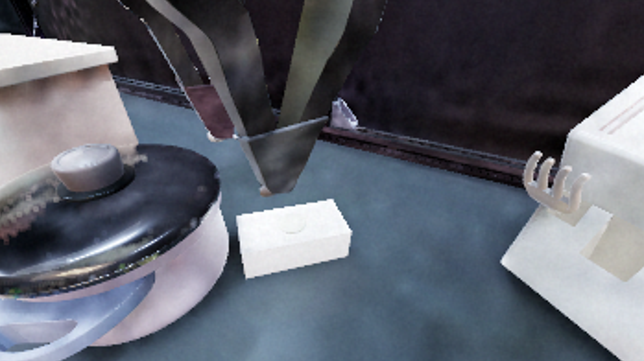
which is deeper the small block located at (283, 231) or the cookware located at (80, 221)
the small block
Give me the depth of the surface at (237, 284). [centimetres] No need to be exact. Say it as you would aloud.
seventeen centimetres
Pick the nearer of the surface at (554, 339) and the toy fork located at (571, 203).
the toy fork located at (571, 203)
